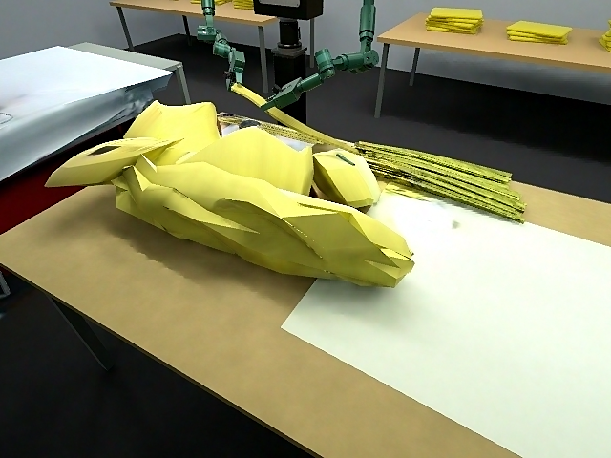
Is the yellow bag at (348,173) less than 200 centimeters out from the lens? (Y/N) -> Y
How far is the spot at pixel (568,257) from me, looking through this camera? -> 109.0 centimeters
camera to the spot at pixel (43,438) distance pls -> 139.9 centimeters
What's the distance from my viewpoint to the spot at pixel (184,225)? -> 108.5 centimeters
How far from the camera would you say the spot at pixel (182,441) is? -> 138.7 centimeters
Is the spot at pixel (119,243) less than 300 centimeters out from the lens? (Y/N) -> Y
